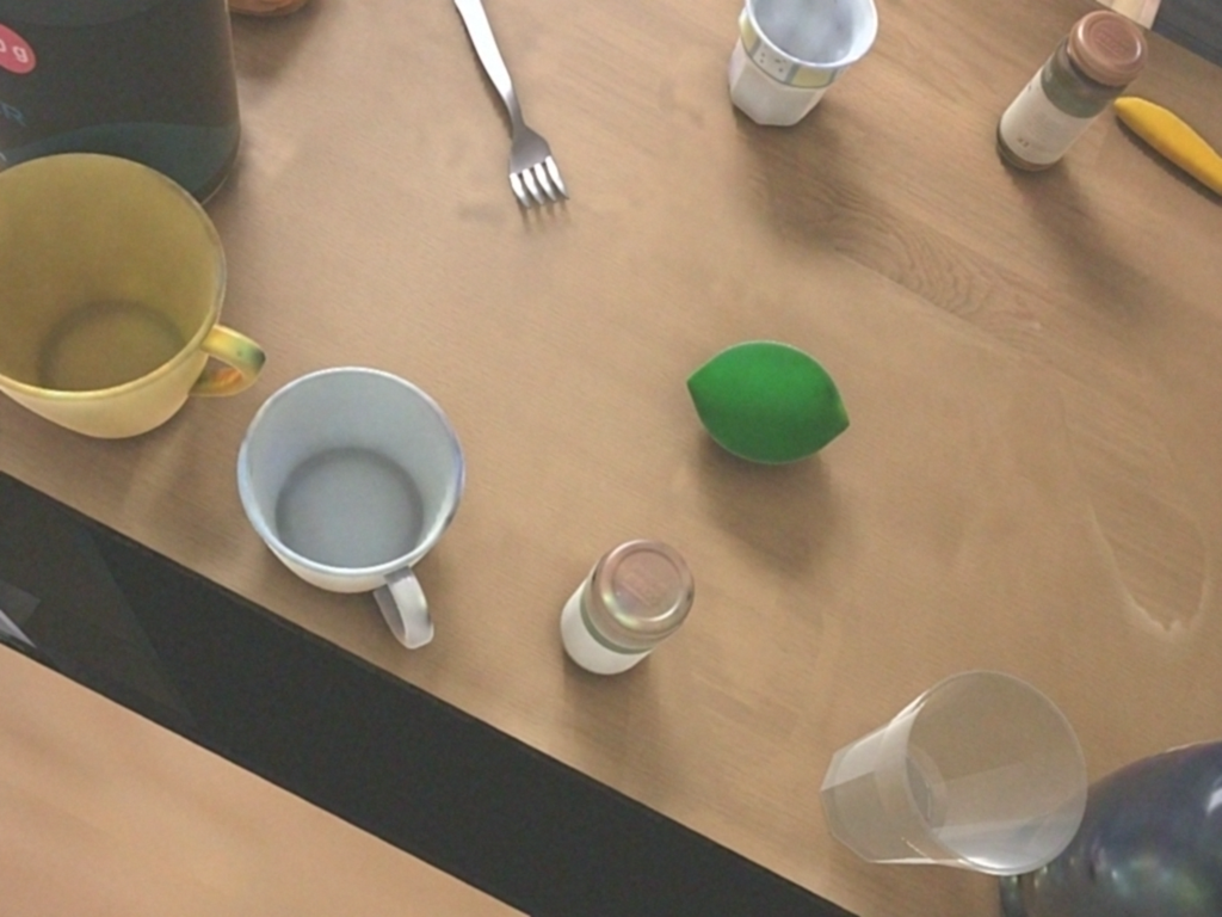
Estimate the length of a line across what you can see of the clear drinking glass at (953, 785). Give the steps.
Actual size ≈ 8.6 cm
Edges: (946, 865), (965, 671)
Apparent size = √((965 − 946)² + (865 − 671)²) = 195 px
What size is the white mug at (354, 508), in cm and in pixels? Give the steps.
Actual size ≈ 10.7 cm
Edges: (307, 581), (429, 396)
Apparent size = √((429 − 307)² + (581 − 396)²) = 222 px
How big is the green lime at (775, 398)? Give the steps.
Actual size ≈ 7.3 cm
Edges: (708, 432), (828, 372)
Apparent size = √((828 − 708)² + (432 − 372)²) = 134 px
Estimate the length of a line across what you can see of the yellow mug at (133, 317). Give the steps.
Actual size ≈ 13.5 cm
Edges: (133, 161), (133, 435)
Apparent size = 435 − 161 = 274 px
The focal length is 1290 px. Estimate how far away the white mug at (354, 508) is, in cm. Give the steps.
Distance = focal length × actual size ÷ apparent size = 1290 × 10.7 ÷ 222 = 62.2 cm
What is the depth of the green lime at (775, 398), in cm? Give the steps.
Distance = focal length × actual size ÷ apparent size = 1290 × 7.3 ÷ 134 = 70.3 cm
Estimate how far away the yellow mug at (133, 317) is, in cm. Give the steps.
Distance = focal length × actual size ÷ apparent size = 1290 × 13.5 ÷ 274 = 63.6 cm
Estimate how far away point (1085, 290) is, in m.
0.845
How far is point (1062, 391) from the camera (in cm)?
81.3
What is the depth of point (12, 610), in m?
1.353
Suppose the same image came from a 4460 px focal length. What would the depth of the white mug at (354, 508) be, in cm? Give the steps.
Distance = focal length × actual size ÷ apparent size = 4460 × 10.7 ÷ 222 = 215.0 cm
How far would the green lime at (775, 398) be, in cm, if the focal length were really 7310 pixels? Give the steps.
Distance = focal length × actual size ÷ apparent size = 7310 × 7.3 ÷ 134 = 398.2 cm
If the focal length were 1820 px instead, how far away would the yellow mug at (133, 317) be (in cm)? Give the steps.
Distance = focal length × actual size ÷ apparent size = 1820 × 13.5 ÷ 274 = 89.7 cm
